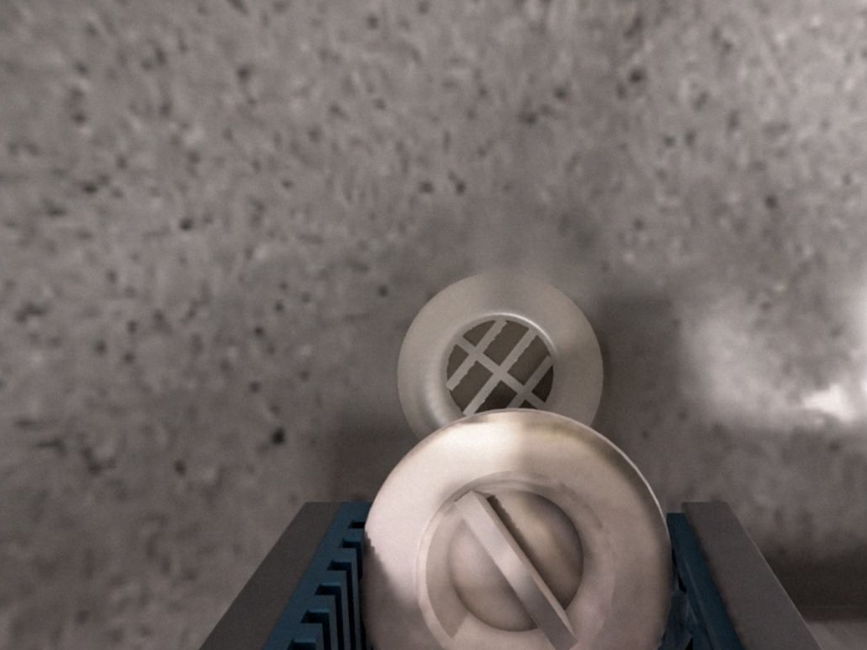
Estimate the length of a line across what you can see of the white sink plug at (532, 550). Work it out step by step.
Real span ≈ 3.4 cm
Endpoints: (364, 550), (672, 550)
Span in pixels = 672 - 364 = 308 px
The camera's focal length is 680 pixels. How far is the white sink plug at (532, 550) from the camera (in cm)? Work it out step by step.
Depth = focal length × real span / span in pixels = 680 × 3.4 / 308 = 7.5 cm
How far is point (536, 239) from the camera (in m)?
0.196
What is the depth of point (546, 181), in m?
0.193
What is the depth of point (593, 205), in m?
0.194
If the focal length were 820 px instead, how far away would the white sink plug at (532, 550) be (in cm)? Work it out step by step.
Depth = focal length × real span / span in pixels = 820 × 3.4 / 308 = 9.1 cm
